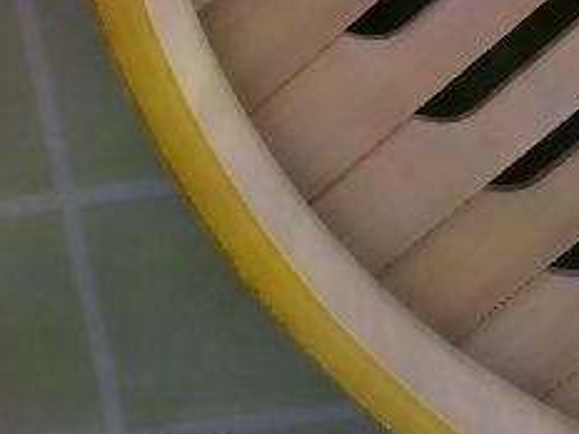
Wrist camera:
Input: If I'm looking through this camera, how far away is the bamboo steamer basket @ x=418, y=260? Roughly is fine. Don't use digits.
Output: Twenty-two centimetres.
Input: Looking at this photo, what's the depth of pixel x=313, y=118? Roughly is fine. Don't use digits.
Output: Twenty-two centimetres.
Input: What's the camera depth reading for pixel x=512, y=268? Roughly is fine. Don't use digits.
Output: Twenty-two centimetres.
